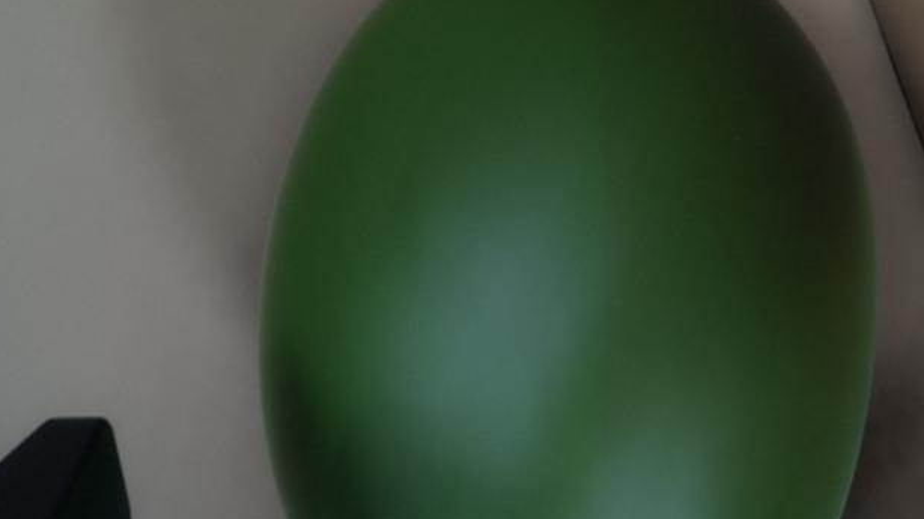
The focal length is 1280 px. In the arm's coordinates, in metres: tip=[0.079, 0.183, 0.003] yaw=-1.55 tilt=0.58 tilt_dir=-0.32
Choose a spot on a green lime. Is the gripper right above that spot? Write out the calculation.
Green lime: pixel (568, 164)
Where the gripper would land: (643, 460)
Error right in the image: about -0.006 m
Error up in the image: about 0.022 m
Image right, in the arm's axes = (cos(yaw), sin(yaw)) = (cos(-1.55), sin(-1.55)) = (0.021, -1.000)
Image up, in the arm's axes = (-sin(yaw), cos(yaw)) = (1.000, 0.021)
Move = error right * image right + error up * image up = -0.006 * (0.021, -1.000) + 0.022 * (1.000, 0.021) = (0.022, 0.006) m
Target = tip + move = (0.079, 0.183) + (0.022, 0.006) = (0.101, 0.189) m
Distance to move = sqrt(0.022^2 + 0.006^2) = 0.023 m
Lined up (within 0.02 m)? 0.023 >= 0.02, so no
